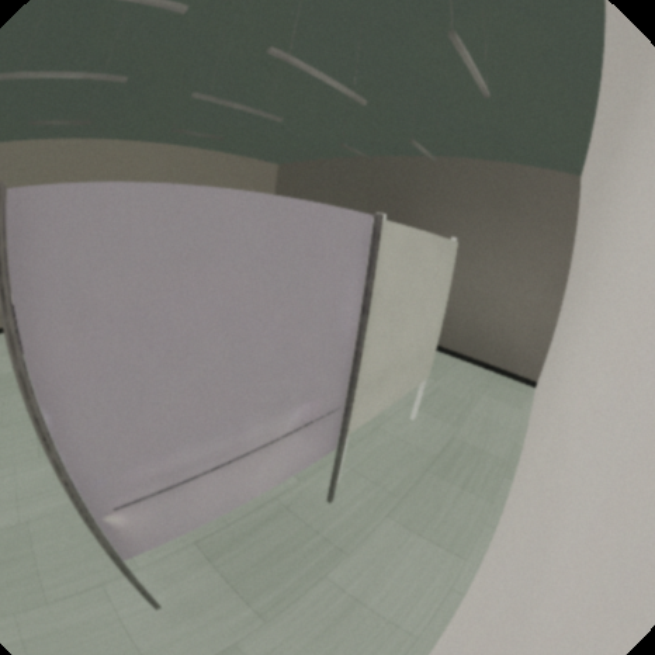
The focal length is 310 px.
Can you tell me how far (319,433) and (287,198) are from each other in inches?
42.03

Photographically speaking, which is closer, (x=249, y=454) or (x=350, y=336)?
(x=249, y=454)

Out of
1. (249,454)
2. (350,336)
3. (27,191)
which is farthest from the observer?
(350,336)

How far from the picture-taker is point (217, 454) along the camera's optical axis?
3.179ft

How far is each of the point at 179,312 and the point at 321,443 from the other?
1021 millimetres

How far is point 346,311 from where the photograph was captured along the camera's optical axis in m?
1.31

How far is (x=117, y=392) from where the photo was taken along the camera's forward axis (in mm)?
653

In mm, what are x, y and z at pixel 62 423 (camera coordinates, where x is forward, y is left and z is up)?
(537, 668, -239)

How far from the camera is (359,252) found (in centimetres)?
125.7

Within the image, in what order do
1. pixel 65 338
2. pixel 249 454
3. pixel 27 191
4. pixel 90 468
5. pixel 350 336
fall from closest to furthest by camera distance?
pixel 27 191 < pixel 65 338 < pixel 90 468 < pixel 249 454 < pixel 350 336

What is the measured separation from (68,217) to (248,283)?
0.55 metres

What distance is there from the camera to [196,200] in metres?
0.69

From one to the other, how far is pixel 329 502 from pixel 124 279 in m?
1.73

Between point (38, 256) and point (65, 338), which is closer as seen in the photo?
point (38, 256)

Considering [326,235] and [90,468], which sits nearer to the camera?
[90,468]

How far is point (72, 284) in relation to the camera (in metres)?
0.51

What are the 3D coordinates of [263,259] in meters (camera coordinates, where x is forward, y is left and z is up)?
(0.910, 0.196, 0.210)

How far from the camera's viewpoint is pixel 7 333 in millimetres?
385

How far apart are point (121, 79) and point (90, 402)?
1.66m

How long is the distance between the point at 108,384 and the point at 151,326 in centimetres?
19.1

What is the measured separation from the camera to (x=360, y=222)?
120.9cm

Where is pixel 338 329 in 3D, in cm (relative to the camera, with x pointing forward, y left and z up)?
(129.7, -4.5, -0.9)

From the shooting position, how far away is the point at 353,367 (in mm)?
1456
